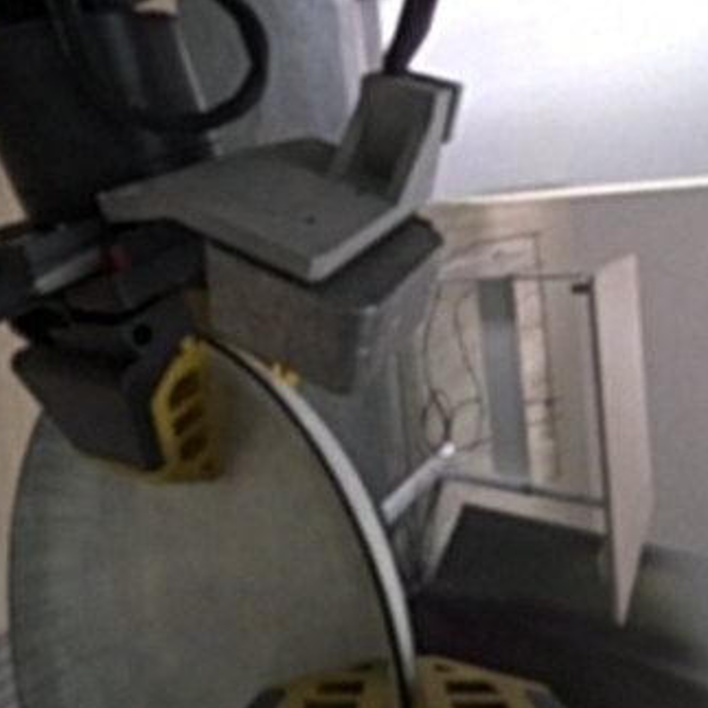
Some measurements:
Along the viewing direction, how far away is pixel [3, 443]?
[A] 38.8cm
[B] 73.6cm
A
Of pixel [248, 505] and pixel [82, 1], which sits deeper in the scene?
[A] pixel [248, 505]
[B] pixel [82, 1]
A
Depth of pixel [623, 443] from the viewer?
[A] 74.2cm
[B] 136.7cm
B
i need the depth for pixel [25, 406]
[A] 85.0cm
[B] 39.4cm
B
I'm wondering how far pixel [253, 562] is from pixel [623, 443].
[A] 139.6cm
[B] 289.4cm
A
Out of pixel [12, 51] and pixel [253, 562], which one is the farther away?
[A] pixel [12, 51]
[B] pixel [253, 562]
B
